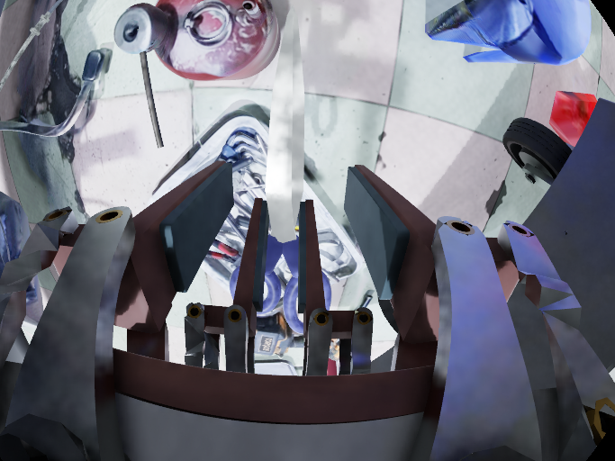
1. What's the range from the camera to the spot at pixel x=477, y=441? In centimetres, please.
1.1 cm
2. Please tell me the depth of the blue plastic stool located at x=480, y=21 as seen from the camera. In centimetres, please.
14.9 cm
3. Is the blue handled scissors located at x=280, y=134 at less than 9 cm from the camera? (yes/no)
no
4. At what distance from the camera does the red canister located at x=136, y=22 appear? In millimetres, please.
117 mm
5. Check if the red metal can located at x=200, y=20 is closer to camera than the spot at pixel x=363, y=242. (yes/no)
no
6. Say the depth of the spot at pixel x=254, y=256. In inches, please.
4.8 in
